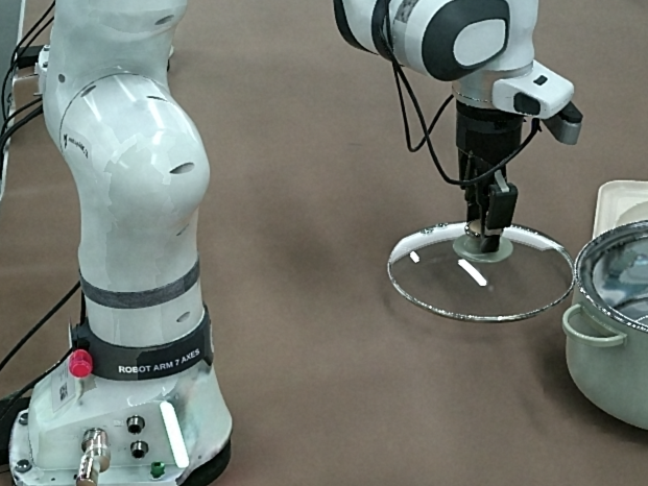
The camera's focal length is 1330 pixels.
how far between point 399,135 and point 546,98
(1) 0.3 metres
(2) 1.1 metres
(3) 0.2 metres
(4) 0.6 metres
4
Along the viewing direction, how far away is the clear glass pot lid at pixel 436,250?
(1) 0.8 metres
(2) 1.6 metres
(3) 0.4 metres
2
Is point 145,435 further away from the camera than point 385,114?
(1) Yes
(2) No
2
Let me know the depth of point 399,135.
(1) 3.9 metres
(2) 2.0 metres
2
what depth is point 191,420 at
(1) 1.3 metres
(2) 4.3 metres
(3) 2.4 metres
1
Say the depth of point 402,61.
(1) 0.8 metres
(2) 1.4 metres
2
